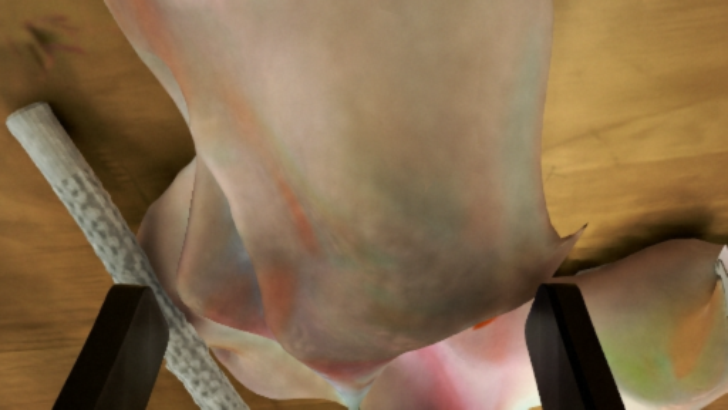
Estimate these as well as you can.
1. Taking depth into account, what's the distance between pixel 80,79 and the white rope at pixel 66,161?
A: 26 mm
B: 13 mm
A
2. For this image, is pixel 152,332 less than 60 mm away from the camera?
A: Yes
B: No
B
3. Along the viewing direction, how far away is pixel 130,36?
A: 75 mm
B: 122 mm
B
4. Is it the white rope at pixel 66,161 or pixel 107,358 that's closer to the camera?
A: the white rope at pixel 66,161
B: pixel 107,358
B
5. What's the distance to pixel 80,79 from the camera position?
A: 292 mm
B: 95 mm
C: 167 mm
C
